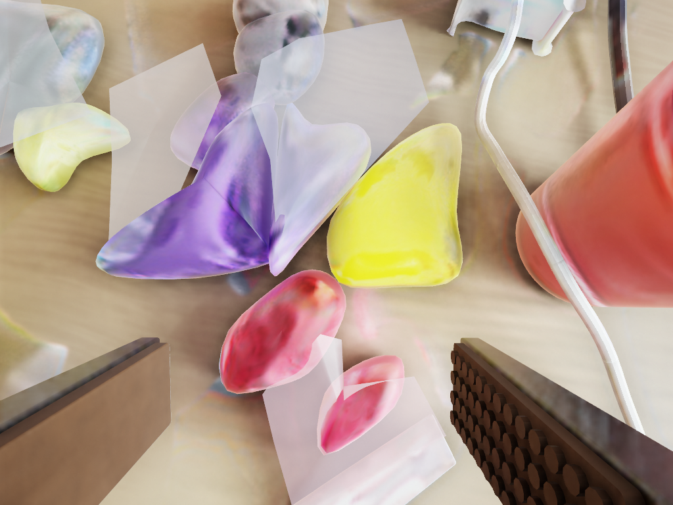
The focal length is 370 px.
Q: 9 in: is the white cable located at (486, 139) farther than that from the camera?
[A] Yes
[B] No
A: [B]
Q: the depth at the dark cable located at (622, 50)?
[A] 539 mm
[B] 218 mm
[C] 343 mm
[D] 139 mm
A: [D]
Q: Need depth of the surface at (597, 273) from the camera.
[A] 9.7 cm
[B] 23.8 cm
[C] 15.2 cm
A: [A]
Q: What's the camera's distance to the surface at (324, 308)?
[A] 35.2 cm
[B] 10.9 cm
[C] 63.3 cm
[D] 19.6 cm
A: [B]
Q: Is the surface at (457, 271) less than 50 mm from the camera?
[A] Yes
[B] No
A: [B]
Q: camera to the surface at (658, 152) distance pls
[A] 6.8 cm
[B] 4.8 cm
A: [A]
